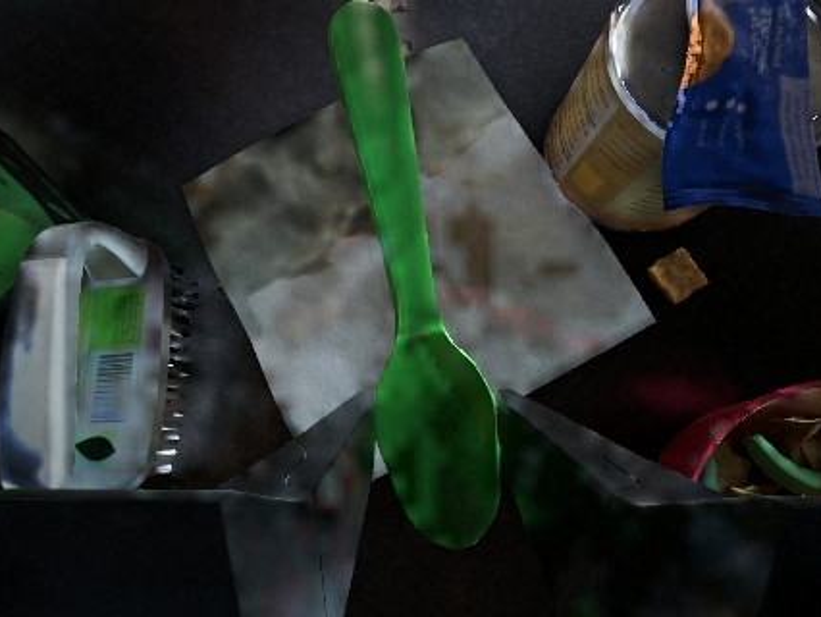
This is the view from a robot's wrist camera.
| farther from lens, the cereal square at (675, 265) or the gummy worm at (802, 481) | the cereal square |
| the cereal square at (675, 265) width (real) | 2 cm |
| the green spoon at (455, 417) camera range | 11 cm |
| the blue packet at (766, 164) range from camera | 11 cm |
